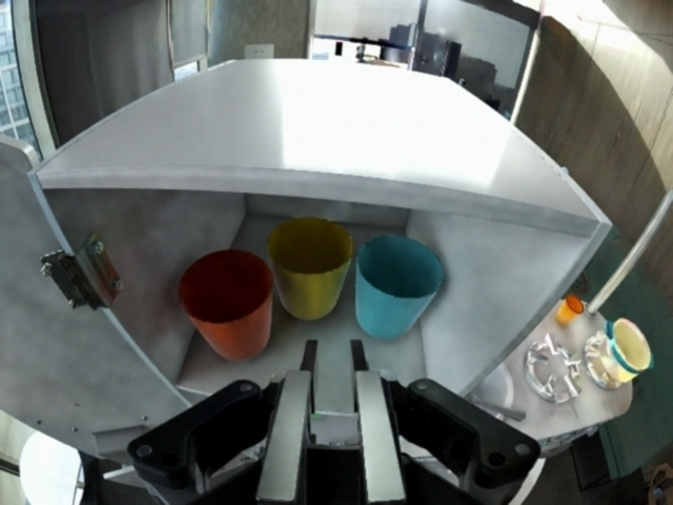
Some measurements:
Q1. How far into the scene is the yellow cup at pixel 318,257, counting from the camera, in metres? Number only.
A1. 0.323

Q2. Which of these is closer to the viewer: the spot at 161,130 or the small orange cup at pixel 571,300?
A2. spot at 161,130

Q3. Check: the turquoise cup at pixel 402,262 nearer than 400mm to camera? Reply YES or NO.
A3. YES.

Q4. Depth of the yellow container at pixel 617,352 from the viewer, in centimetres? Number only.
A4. 35.9

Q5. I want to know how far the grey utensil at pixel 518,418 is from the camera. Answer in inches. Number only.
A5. 13.6

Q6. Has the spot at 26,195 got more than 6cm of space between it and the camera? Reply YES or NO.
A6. YES.

